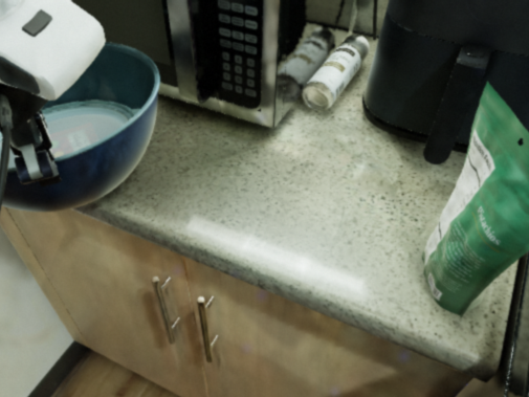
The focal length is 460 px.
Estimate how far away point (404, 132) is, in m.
0.68
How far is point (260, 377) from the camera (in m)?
0.86
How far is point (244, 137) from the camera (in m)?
0.70
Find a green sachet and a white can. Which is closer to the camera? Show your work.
Green sachet: at (494, 230), depth ≈ 40.9 cm
White can: at (334, 84), depth ≈ 70.8 cm
Comparison: 40.9 < 70.8
Answer: green sachet
